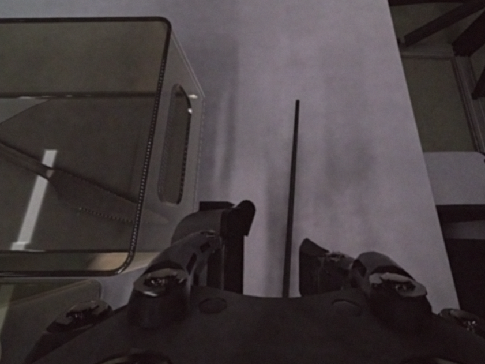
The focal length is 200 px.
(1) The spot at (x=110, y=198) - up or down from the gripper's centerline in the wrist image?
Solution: up
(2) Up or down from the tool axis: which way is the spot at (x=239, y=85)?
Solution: up
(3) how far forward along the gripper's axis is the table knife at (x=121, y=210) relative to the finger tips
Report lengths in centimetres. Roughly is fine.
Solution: 4 centimetres
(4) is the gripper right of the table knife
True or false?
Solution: true
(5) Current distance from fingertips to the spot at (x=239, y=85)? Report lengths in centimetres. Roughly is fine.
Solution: 16 centimetres
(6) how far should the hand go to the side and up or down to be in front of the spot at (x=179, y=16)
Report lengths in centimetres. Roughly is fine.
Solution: left by 11 centimetres; up by 23 centimetres
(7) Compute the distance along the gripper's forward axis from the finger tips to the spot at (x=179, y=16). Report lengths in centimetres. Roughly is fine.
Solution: 10 centimetres
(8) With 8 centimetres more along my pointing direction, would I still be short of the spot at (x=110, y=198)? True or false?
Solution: false
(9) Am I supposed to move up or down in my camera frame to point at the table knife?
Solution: up
